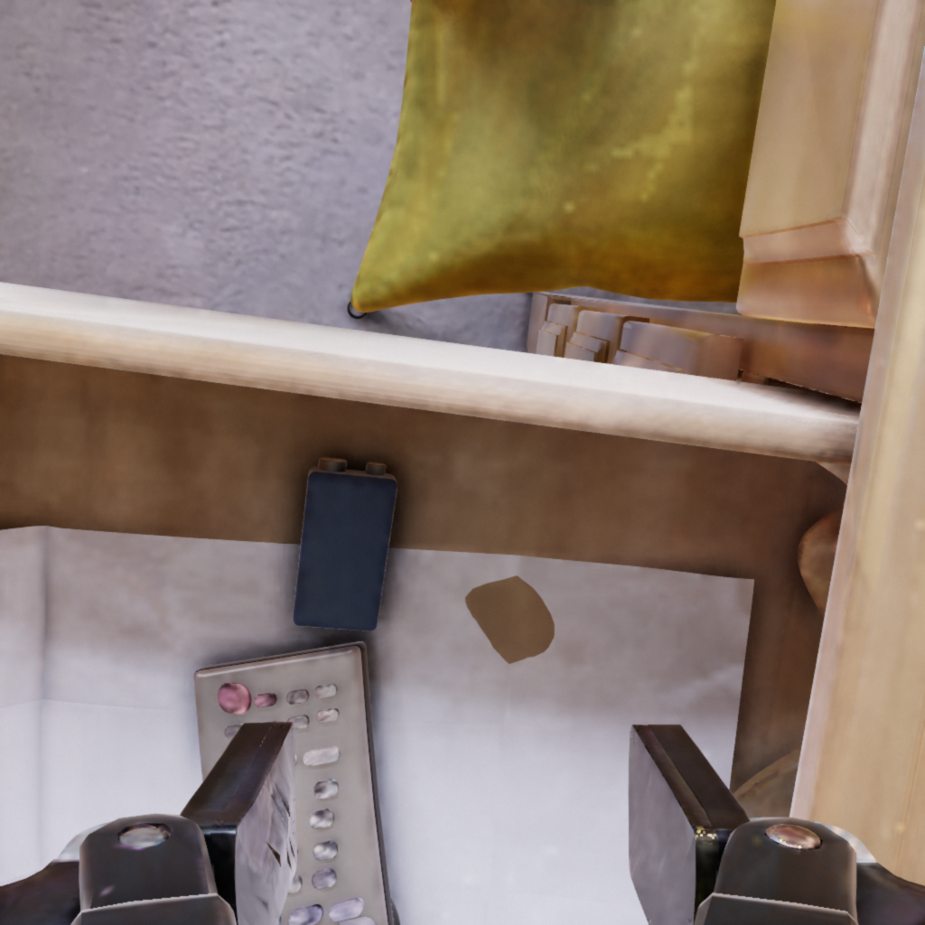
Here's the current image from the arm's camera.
* **the block battery @ (336, 518) length estimate (meters):** 0.046
* **the block battery @ (336, 518) width across (meters):** 0.025
* **the block battery @ (336, 518) depth (from camera) (meters):** 0.310
